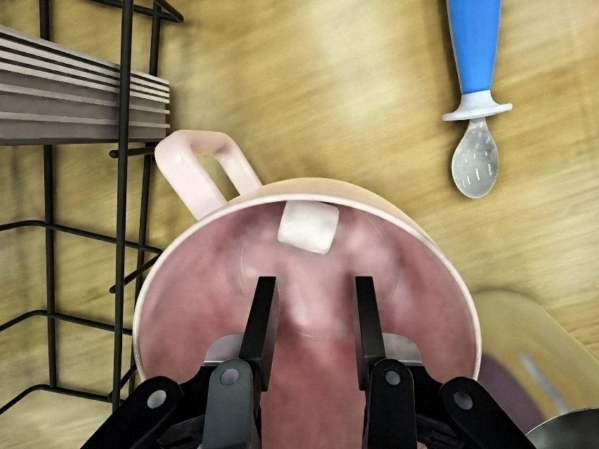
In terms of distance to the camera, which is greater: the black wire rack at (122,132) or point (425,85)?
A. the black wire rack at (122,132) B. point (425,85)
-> B.
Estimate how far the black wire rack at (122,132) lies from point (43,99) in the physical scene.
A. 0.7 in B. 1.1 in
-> B.
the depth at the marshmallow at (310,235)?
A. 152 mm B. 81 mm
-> A.
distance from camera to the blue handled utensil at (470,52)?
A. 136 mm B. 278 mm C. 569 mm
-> A.
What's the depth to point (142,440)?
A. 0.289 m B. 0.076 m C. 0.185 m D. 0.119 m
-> B.
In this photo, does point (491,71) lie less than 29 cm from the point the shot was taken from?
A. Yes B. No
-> A.
